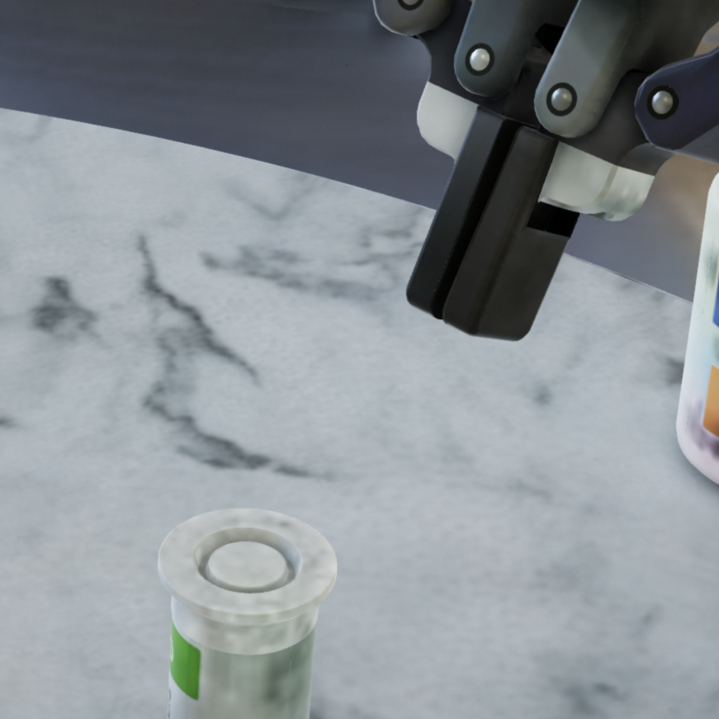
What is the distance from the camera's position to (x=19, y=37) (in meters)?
1.612

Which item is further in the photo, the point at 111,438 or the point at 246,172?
the point at 246,172

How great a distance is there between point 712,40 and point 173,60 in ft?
0.865

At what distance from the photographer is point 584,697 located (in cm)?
74.8

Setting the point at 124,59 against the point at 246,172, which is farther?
the point at 124,59

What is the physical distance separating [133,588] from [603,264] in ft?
2.445

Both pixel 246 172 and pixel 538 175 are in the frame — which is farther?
pixel 246 172

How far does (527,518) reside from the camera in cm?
80.5

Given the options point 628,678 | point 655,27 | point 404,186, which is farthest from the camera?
point 404,186

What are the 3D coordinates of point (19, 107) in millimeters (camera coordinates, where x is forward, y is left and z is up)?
(1585, 164, 121)

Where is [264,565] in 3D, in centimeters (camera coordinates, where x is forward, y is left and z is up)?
(63.8, 1.8, -4.0)

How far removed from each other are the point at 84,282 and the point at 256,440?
0.278 ft

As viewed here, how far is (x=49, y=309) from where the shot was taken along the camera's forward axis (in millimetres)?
870

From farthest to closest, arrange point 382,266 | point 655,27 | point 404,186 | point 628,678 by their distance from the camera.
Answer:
point 404,186 → point 382,266 → point 628,678 → point 655,27

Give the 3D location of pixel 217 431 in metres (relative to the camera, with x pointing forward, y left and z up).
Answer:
(0.828, 0.036, -0.018)

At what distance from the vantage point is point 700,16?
57.2 cm

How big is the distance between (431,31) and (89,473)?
25.6 centimetres

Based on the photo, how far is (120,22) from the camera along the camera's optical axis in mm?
1623

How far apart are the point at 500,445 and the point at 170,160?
0.161 metres

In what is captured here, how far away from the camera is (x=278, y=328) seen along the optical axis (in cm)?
87.0

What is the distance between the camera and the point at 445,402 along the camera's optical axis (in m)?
0.846

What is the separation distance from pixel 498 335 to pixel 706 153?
2.01 inches

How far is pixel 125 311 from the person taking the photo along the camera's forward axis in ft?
2.859
